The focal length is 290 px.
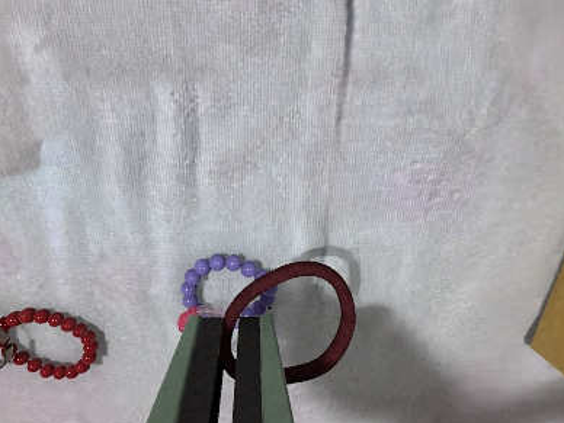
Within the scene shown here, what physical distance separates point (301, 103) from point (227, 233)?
7.7cm

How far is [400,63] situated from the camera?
0.135 m

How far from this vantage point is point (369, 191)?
15.7 cm

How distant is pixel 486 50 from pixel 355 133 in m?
0.064

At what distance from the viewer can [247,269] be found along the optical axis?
15.8 centimetres

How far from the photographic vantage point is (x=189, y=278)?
158 millimetres

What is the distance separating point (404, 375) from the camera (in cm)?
24.0

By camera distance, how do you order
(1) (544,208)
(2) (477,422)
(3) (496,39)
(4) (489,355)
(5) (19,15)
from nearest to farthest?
(5) (19,15)
(3) (496,39)
(1) (544,208)
(4) (489,355)
(2) (477,422)

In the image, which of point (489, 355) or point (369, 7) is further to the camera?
point (489, 355)

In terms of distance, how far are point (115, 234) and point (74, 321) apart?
0.070 meters

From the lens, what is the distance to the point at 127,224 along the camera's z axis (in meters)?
0.150

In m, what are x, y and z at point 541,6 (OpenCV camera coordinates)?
(0.109, -0.087, 0.135)

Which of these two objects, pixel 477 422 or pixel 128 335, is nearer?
pixel 128 335

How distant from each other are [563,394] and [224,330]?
0.897 ft

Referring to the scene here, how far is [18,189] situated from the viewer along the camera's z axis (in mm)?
136

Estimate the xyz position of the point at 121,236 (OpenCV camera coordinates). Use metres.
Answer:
(-0.090, 0.013, 0.152)

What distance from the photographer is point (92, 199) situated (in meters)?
0.142

